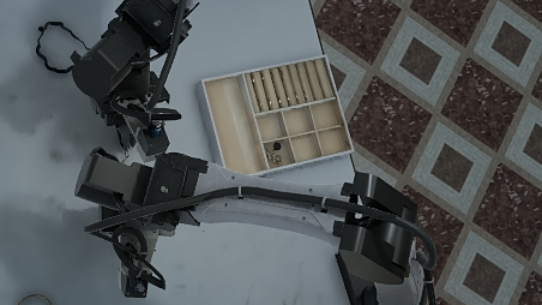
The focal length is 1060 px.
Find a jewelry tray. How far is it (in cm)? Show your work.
Pixel: (229, 99)
Edge pixels: (262, 67), (287, 169)
Span in pixels = sqrt((287 - 262)^2 + (169 - 67)^2) = 105 px
True span ≈ 15.8 cm
Depth = focal length * true span / span in pixels = 1060 * 15.8 / 105 = 159.5 cm
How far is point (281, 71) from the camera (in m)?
1.59
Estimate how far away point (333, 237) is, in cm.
115.6
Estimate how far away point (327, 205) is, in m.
1.15
